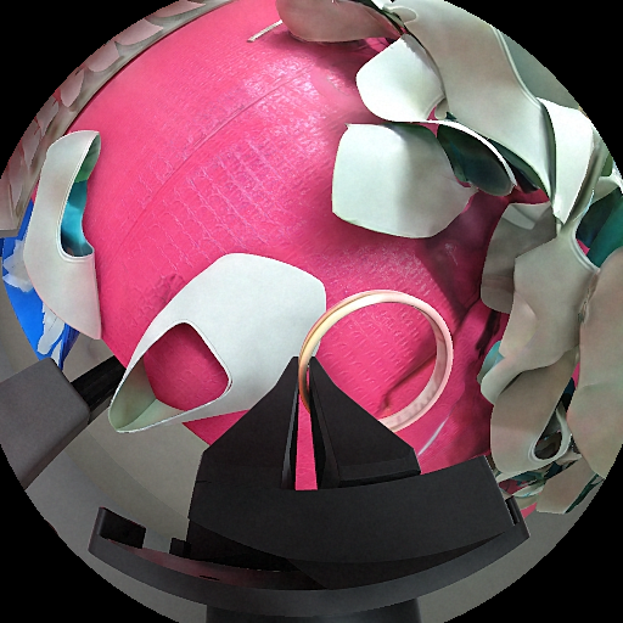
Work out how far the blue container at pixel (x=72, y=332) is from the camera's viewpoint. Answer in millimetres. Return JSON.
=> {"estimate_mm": 362}
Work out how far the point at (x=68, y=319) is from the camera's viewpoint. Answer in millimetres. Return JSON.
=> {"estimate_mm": 149}
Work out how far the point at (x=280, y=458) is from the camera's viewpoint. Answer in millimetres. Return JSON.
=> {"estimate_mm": 44}
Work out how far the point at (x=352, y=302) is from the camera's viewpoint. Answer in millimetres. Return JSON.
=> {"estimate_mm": 102}
